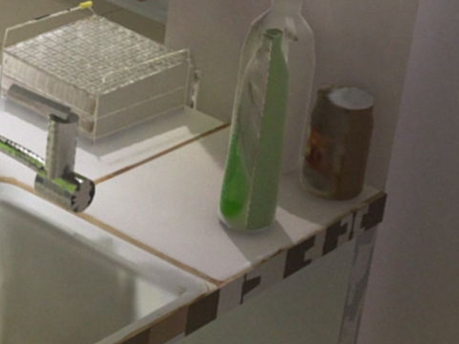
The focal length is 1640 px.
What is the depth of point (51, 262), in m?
1.891
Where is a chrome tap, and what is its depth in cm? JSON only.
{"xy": [59, 180], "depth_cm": 152.9}
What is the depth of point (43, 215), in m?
1.903
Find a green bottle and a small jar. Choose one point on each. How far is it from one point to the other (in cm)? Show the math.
Green bottle: at (261, 96), depth ≈ 185.5 cm
Small jar: at (335, 171), depth ≈ 200.6 cm
Difference across the image ≈ 13.2 cm
Depth difference = 200.6 - 185.5 = 15.1 cm
Total distance = √(difference across the image² + depth difference²) = √(13.2² + 15.1²) = 20.1 cm
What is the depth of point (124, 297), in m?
1.833
